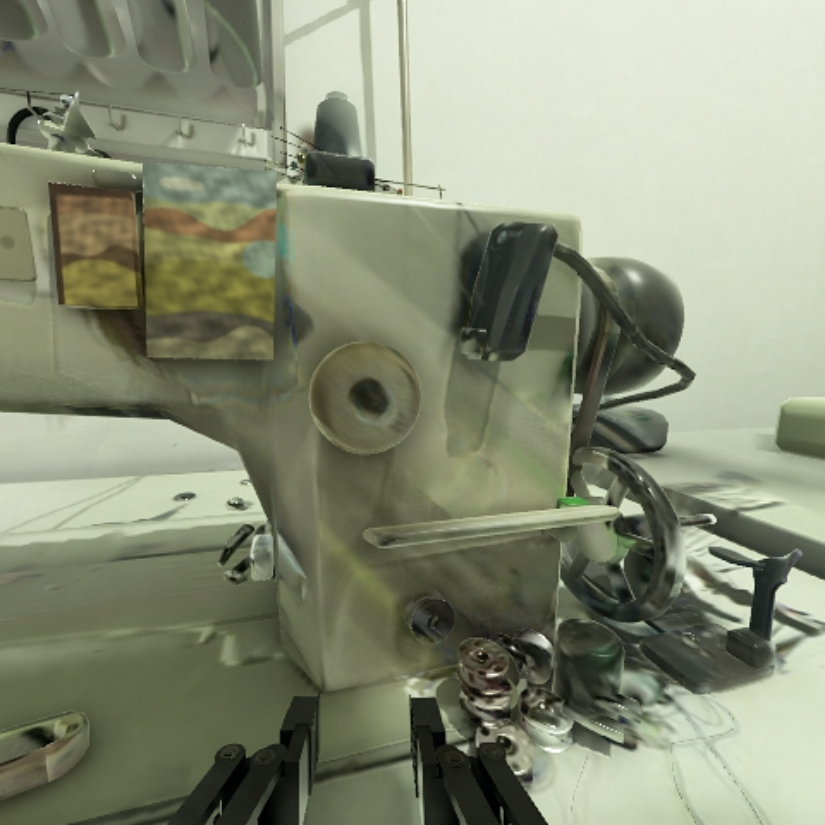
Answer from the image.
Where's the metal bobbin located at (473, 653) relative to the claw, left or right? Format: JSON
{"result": "right"}
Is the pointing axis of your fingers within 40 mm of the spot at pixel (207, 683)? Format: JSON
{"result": false}
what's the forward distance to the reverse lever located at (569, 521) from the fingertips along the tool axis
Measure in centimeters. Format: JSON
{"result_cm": 2}
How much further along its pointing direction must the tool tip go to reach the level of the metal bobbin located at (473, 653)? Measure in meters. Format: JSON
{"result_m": 0.03}
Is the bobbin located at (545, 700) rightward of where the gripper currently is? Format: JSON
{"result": true}
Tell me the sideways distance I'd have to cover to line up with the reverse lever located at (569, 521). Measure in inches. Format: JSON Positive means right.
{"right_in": 3}
